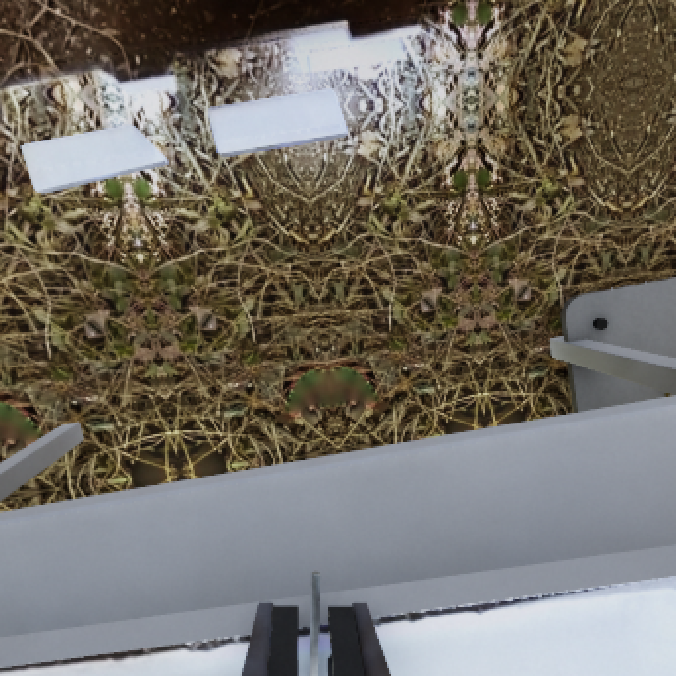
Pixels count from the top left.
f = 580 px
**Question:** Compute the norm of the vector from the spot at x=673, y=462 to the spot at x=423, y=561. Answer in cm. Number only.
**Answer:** 16.4

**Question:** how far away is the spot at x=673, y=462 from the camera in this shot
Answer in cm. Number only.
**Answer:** 37.0

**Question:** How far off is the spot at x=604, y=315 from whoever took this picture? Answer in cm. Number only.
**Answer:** 84.0

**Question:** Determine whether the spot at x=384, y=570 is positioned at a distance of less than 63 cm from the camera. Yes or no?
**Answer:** yes

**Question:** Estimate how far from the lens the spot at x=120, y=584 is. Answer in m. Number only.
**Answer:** 0.355

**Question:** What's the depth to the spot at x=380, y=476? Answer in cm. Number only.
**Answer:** 35.9

